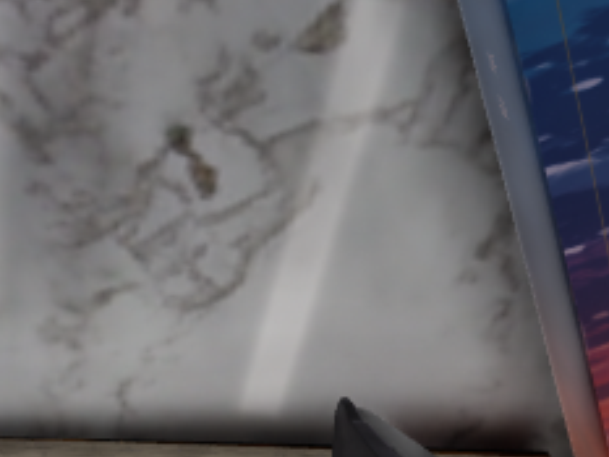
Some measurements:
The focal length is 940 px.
Q: Depth of the spot at x=3, y=82 from the viewer, in millimetres?
A: 149
Q: Depth of the spot at x=111, y=437 from the viewer, in millimetres?
A: 180
Q: Depth of the spot at x=477, y=176 from the viewer, in millimetres?
A: 168
Q: Depth of the spot at x=348, y=437 from the viewer, in millimetres?
A: 139
Q: Depth of the spot at x=524, y=37 from the viewer, in millimetres?
A: 132
Q: Depth of the spot at x=463, y=398 from the viewer, in millimetres?
A: 188
